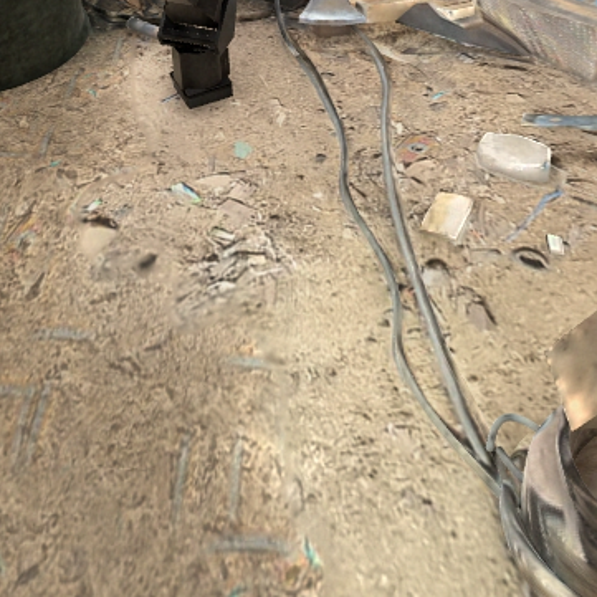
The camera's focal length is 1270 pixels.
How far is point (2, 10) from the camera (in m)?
1.64
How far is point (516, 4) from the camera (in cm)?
165.9
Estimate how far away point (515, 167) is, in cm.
146.8
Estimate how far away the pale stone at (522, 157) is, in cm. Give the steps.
Real size ≈ 9.2 cm
Edge pixels: (476, 146), (550, 165)
Size in the image = √((550 - 476)² + (165 - 146)²) = 76 px
Distance from the camera = focal length · real size / size in the image = 1270 · 9.2 / 76 = 153.7 cm
